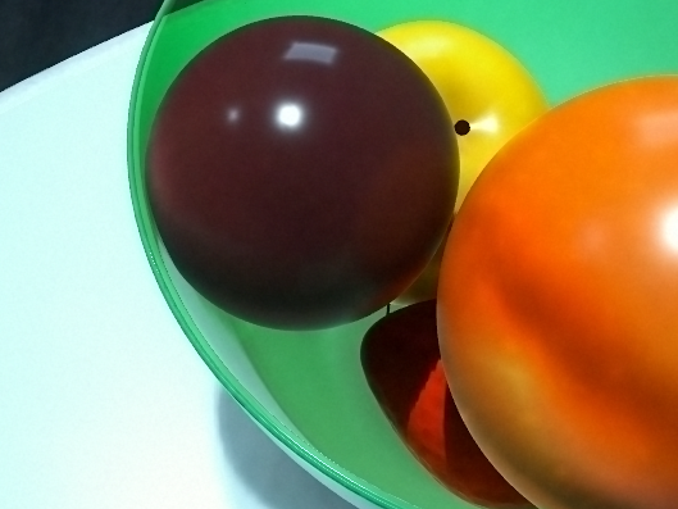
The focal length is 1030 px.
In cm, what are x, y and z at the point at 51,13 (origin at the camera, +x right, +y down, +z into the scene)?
(-47.2, -39.7, 170.7)

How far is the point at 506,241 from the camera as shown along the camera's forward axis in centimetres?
14.0

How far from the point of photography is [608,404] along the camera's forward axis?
5.07 inches

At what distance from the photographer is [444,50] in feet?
0.669

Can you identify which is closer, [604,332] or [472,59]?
[604,332]

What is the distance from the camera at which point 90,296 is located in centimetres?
24.8

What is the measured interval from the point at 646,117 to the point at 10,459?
158 millimetres

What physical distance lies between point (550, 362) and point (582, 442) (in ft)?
0.037

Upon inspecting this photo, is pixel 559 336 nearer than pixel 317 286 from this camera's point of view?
Yes

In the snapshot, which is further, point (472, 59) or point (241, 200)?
point (472, 59)

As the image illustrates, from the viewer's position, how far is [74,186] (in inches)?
10.41

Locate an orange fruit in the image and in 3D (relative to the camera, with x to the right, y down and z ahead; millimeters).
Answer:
[596, 292], at (33, 5, 129)

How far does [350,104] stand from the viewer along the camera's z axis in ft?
0.497

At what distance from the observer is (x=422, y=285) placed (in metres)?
0.206

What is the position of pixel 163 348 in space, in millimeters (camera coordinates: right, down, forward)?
(-41, 22, 242)

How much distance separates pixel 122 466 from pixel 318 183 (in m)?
0.106

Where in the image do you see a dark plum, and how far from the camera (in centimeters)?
[259, 203], 15.0 centimeters

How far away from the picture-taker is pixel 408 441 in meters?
0.200

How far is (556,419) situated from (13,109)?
193mm
